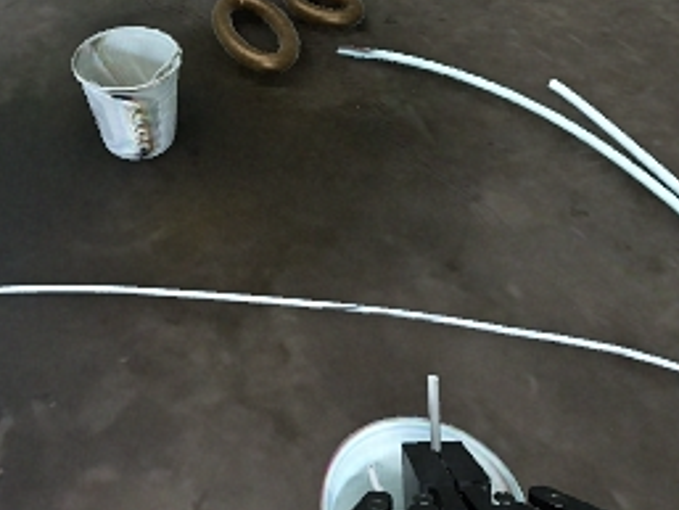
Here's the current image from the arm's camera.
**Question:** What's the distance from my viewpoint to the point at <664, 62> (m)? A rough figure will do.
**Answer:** Approximately 0.43m.

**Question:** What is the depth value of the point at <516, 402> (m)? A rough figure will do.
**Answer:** Approximately 0.28m.

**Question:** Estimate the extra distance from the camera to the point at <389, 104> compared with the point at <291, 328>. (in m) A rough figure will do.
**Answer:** Approximately 0.09m.

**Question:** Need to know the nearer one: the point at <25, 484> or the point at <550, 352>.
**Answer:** The point at <25, 484>.

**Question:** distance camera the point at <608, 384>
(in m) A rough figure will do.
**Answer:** Approximately 0.29m.

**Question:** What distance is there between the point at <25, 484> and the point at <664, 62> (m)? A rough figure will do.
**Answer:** Approximately 0.38m.

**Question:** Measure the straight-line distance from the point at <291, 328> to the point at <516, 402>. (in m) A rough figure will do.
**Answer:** Approximately 0.08m.

